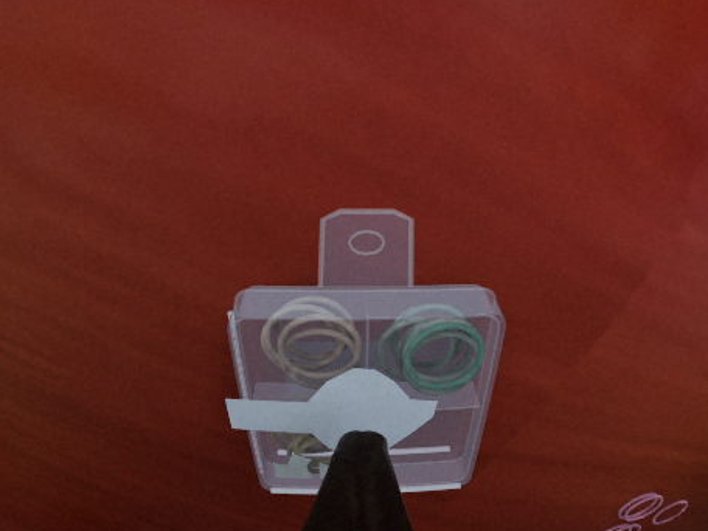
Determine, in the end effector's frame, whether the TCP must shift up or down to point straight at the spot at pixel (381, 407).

down

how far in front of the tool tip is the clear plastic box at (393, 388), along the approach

2.3 centimeters

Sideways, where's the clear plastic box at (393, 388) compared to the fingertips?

0.7 centimeters to the right

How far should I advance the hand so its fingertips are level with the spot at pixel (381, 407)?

2.3 centimeters

